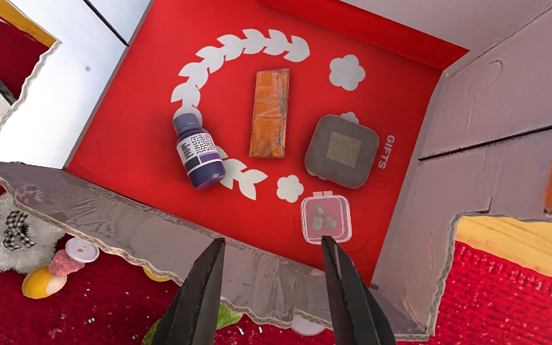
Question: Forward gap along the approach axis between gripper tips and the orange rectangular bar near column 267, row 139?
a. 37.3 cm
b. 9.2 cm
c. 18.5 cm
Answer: b

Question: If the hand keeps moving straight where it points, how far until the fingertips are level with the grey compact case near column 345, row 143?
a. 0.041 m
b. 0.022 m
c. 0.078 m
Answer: c

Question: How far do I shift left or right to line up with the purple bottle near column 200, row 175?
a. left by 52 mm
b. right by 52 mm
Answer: a

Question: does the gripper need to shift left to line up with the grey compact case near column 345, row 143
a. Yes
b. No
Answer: b

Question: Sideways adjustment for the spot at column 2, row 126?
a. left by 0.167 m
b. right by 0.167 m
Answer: a

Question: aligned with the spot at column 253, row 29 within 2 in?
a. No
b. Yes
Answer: a

